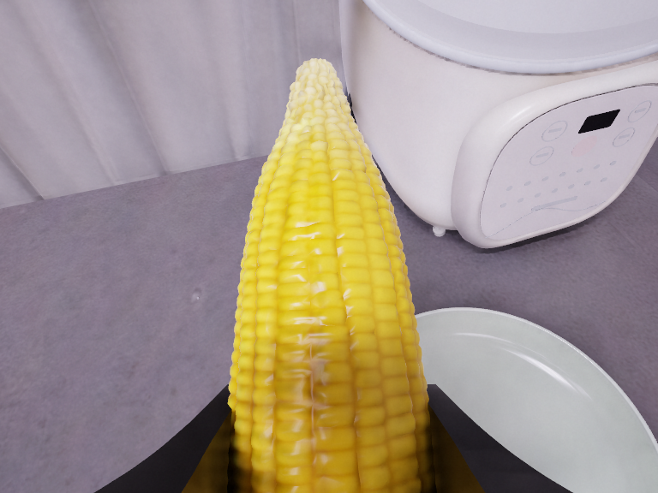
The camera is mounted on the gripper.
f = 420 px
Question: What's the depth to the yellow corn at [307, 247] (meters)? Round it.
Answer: Roughly 0.10 m

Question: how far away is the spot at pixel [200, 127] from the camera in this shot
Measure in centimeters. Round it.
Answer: Roughly 43 cm

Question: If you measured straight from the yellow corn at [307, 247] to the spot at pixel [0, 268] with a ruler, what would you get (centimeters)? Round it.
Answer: Roughly 40 cm

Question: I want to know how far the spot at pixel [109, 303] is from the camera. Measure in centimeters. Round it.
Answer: Roughly 35 cm

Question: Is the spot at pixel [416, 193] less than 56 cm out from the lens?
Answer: Yes

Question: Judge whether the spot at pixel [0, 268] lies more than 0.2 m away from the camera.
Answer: Yes

